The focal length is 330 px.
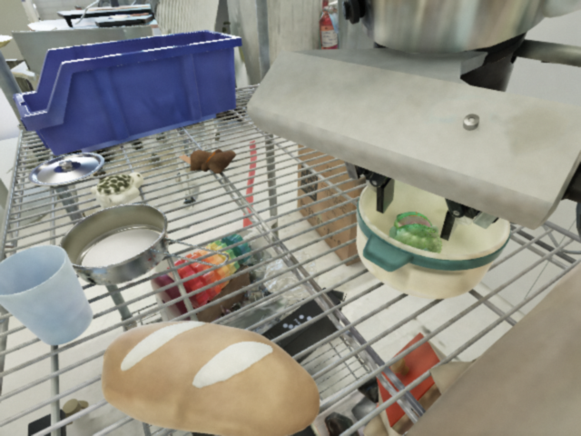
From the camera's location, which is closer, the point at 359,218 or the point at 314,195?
the point at 359,218

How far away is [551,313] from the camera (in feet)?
0.781

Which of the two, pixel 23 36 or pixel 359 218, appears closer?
pixel 359 218

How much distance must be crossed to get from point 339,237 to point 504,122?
1182mm

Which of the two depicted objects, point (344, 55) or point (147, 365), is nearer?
point (344, 55)

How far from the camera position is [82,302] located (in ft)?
0.837

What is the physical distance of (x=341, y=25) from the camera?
5.614ft

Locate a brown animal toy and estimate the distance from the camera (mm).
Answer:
(204, 158), 469 mm

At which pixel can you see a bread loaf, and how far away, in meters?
[185,384], 0.180 meters

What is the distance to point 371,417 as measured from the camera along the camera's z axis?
21.2cm

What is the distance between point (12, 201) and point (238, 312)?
0.356 meters

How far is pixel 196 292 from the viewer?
0.974ft

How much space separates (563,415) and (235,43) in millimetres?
622

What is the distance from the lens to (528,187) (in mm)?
102

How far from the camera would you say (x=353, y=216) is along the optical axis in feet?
3.834

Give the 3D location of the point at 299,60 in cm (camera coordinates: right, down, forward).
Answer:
(0.4, -7.7, 15.9)

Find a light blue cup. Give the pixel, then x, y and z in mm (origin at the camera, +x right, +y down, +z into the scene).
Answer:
(55, 301), at (-165, 58, 230)

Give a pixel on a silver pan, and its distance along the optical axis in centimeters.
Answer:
[121, 233], 36.1 centimeters

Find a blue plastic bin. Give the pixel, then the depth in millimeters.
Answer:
(109, 78), 487 millimeters

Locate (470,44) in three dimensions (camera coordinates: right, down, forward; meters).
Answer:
(0.077, -0.074, 0.139)

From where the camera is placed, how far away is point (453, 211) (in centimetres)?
25.2

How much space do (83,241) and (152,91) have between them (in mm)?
308
